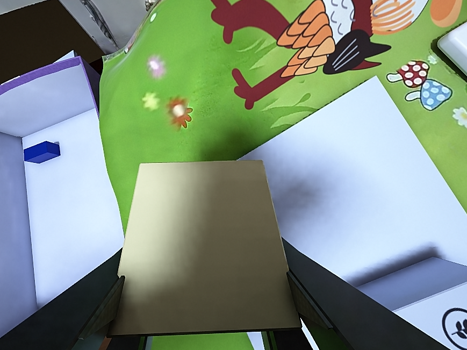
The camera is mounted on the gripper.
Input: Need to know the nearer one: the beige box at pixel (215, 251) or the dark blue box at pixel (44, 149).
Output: beige box
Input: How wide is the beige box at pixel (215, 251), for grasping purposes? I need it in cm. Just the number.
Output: 4.9
